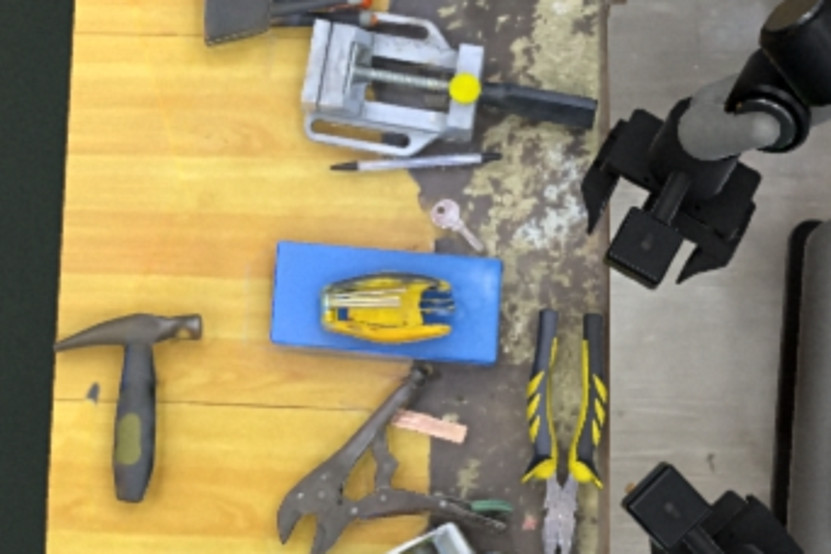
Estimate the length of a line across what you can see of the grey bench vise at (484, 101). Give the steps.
Physical size ≈ 22.5 cm
Opposite edges: (306, 69), (592, 121)
Size in the image = √((592 - 306)² + (121 - 69)²) = 291 px
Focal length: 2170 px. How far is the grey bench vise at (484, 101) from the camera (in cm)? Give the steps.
Depth = focal length · physical size / size in the image = 2170 · 22.5 / 291 = 167.8 cm
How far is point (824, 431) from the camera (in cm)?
228.6
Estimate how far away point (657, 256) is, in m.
1.456
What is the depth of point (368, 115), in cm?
171.0
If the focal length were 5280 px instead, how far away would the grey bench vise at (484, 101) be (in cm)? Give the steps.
Depth = focal length · physical size / size in the image = 5280 · 22.5 / 291 = 408.2 cm
